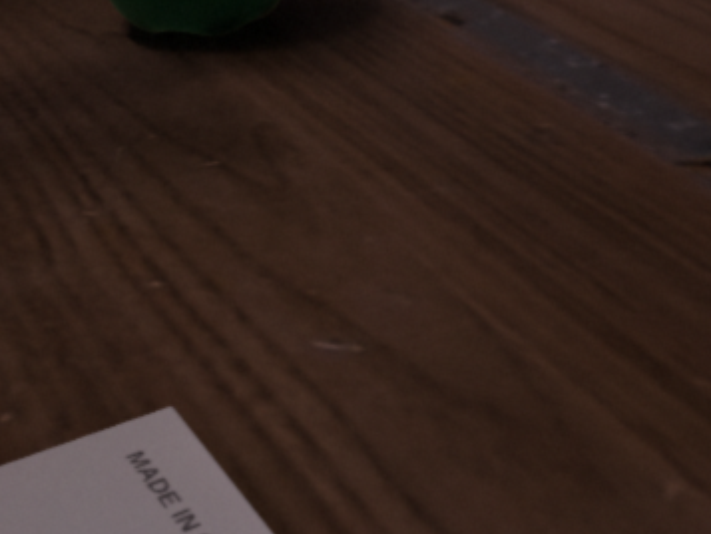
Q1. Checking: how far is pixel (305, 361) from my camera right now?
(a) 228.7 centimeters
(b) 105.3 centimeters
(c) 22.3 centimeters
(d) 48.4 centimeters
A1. c

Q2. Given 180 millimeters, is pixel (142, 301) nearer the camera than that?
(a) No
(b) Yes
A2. a

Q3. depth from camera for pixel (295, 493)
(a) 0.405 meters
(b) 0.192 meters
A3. b

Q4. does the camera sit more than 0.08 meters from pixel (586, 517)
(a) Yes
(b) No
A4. a

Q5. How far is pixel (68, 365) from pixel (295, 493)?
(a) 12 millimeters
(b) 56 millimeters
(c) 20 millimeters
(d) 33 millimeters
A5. b

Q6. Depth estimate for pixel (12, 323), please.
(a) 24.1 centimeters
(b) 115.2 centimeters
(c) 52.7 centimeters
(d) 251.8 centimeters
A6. a

